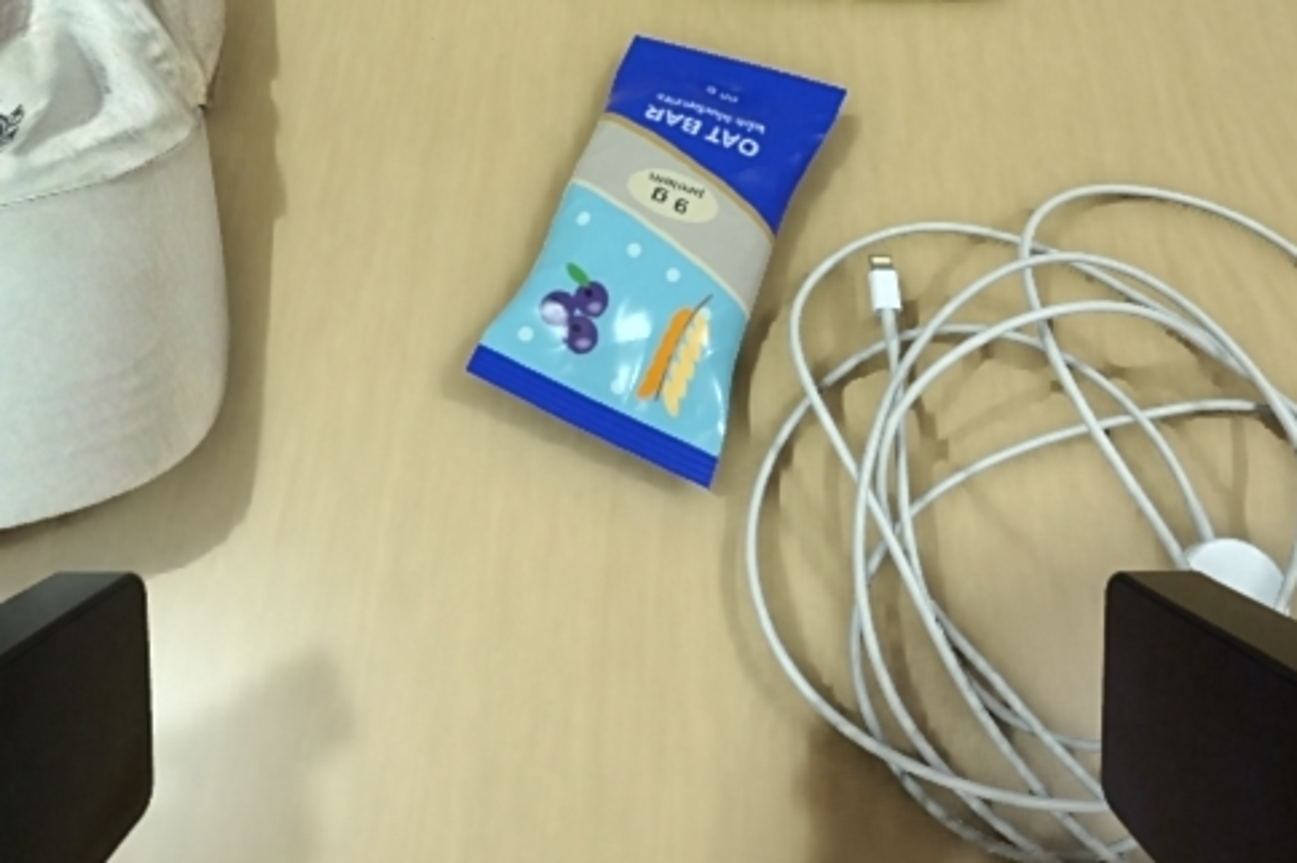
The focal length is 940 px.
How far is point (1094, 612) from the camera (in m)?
0.245
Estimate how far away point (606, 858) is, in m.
0.219
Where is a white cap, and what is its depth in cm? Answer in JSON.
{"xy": [92, 30], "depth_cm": 25.3}
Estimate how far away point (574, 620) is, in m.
0.242
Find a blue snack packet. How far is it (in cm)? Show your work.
Location: (663, 229)
Endpoints: (557, 213), (760, 283)
Size in the image = sqrt((760 - 557)^2 + (283 - 213)^2) = 215 px
True size: about 6.2 cm
Distance = focal length * true size / size in the image = 940 * 6.2 / 215 = 27.1 cm
